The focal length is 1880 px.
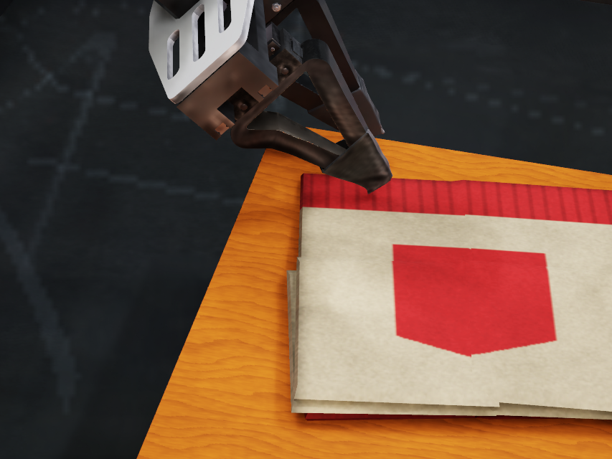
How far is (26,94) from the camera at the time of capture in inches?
42.68

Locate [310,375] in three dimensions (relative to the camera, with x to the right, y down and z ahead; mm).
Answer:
(2, 56, 728)

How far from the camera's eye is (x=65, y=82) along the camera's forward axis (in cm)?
109.7

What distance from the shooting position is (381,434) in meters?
0.72

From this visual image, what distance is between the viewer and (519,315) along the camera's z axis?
0.77 meters

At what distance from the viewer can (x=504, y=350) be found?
2.448 feet

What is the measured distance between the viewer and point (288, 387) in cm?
74.2

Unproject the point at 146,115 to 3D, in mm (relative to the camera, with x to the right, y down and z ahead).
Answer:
(-91, -65, 1073)

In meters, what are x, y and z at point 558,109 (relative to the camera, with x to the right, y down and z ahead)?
(0.148, -0.071, 1.103)

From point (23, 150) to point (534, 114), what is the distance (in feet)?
0.97

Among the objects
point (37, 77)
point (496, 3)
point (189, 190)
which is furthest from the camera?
point (496, 3)

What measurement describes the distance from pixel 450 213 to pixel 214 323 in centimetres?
12.8

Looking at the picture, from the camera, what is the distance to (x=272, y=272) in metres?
0.80

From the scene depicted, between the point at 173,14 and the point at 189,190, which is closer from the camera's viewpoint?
the point at 173,14

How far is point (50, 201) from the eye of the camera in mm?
999

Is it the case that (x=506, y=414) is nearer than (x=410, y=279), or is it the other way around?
(x=506, y=414)

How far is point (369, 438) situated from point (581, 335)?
0.10m

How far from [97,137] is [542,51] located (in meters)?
0.29

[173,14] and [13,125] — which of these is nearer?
[173,14]

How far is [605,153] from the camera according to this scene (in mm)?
1067

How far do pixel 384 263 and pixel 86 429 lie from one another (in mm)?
165

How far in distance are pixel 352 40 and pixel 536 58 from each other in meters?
0.11

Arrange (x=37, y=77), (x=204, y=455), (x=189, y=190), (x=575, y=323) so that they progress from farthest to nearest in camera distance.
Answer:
(x=37, y=77), (x=189, y=190), (x=575, y=323), (x=204, y=455)
